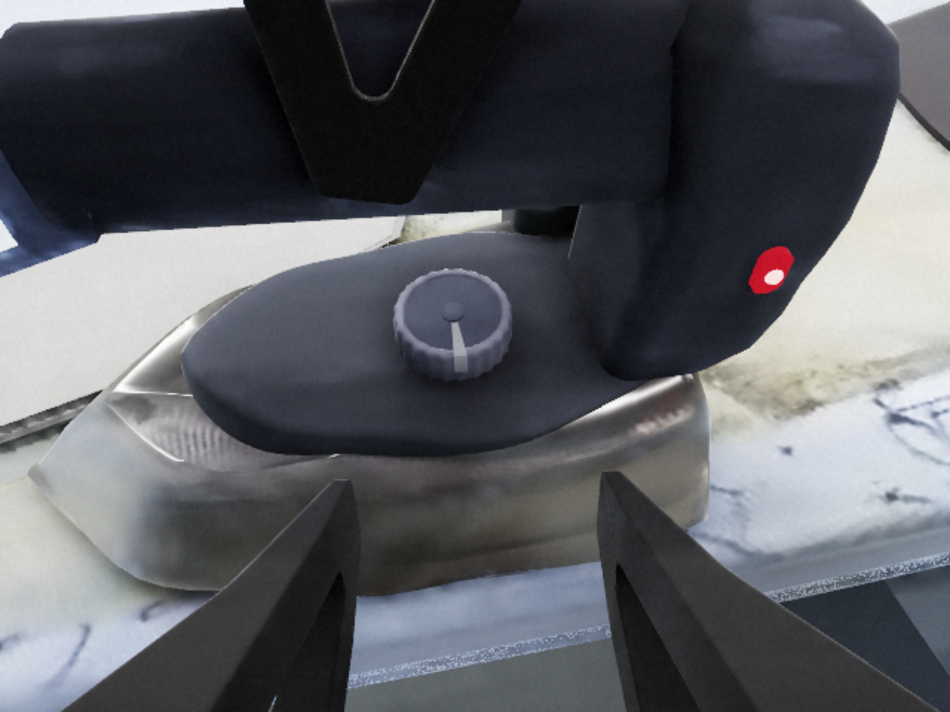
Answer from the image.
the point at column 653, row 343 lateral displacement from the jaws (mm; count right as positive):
+38
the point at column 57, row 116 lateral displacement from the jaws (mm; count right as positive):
-58
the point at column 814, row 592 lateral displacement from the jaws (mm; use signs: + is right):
+111
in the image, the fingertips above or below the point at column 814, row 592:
above
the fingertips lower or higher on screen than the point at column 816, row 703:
higher
